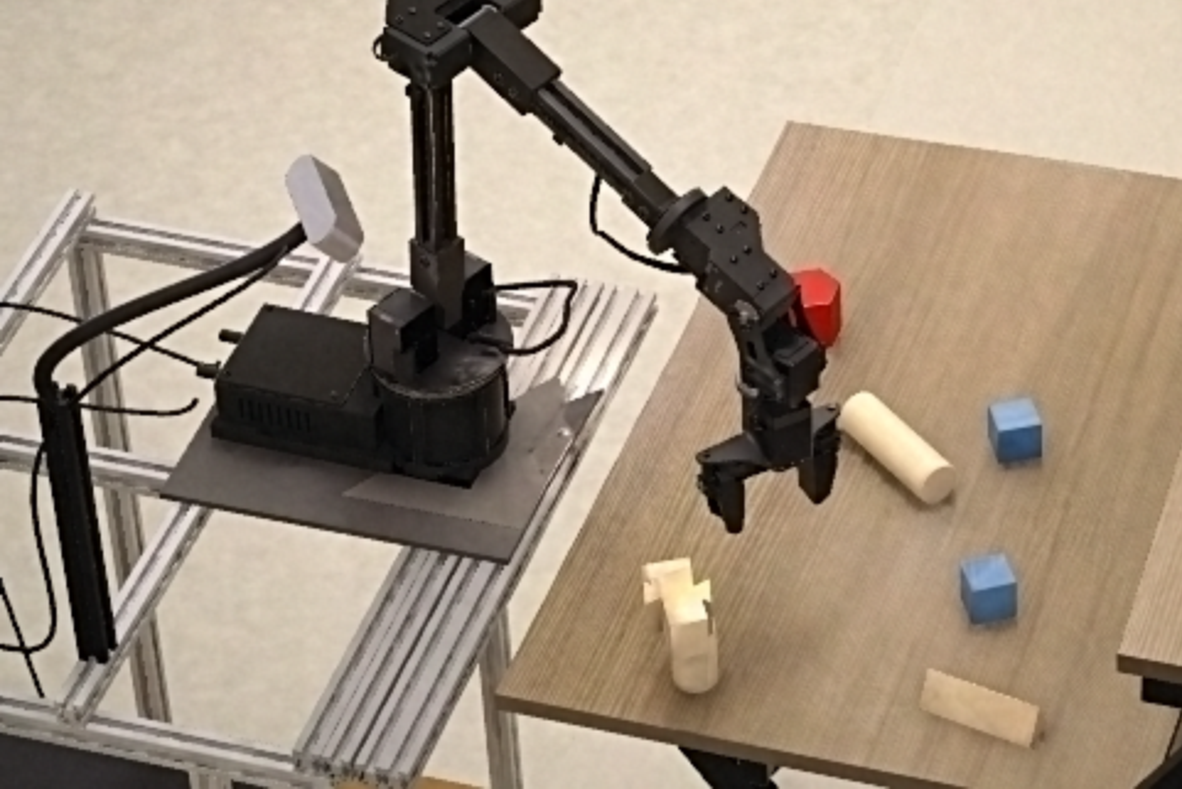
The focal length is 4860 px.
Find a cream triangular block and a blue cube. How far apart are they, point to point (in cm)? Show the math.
Cream triangular block: at (964, 706), depth ≈ 309.6 cm
Blue cube: at (994, 581), depth ≈ 315.8 cm
Gap in the image plane ≈ 7.8 cm
Depth gap = 315.8 − 309.6 = 6.2 cm
Total distance = √(gap in the image plane² + depth gap²) = √(7.8² + 6.2²) = 10.0 cm
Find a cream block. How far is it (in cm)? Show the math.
Location: (677, 593)
Edges: (673, 560), (682, 658)
Span in pixels = √((682 − 673)² + (658 − 560)²) = 98 px
Real span ≈ 6.6 cm
Depth = focal length × real span ÷ span in pixels = 4860 × 6.6 ÷ 98 = 327.3 cm
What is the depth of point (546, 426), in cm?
333.4
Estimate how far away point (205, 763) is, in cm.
314.5
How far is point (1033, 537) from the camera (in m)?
3.24
